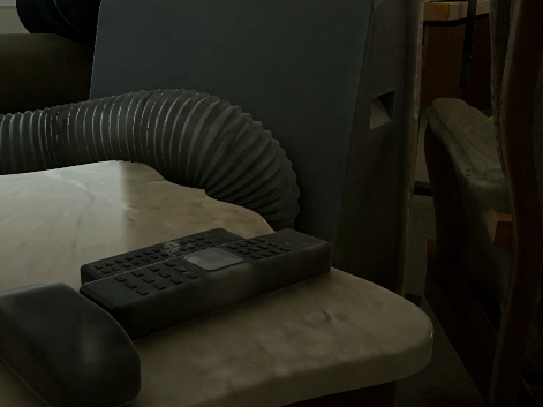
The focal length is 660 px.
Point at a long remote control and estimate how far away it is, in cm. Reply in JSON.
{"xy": [70, 370], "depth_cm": 30.3}
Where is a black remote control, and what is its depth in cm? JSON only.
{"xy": [149, 303], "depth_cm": 39.3}
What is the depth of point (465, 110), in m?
0.959
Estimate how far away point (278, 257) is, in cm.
45.9
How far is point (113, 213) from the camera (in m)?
0.640
